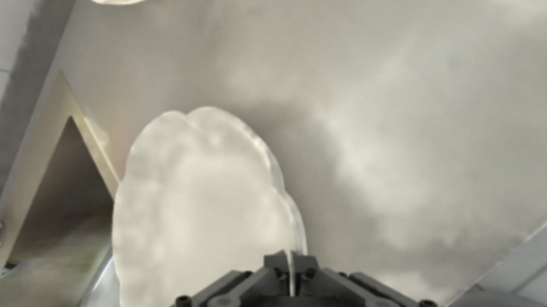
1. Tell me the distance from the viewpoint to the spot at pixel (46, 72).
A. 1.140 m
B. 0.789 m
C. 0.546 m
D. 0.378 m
C
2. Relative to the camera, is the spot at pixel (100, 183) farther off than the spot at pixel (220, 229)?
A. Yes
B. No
A
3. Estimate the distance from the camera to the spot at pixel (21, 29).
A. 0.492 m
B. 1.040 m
A
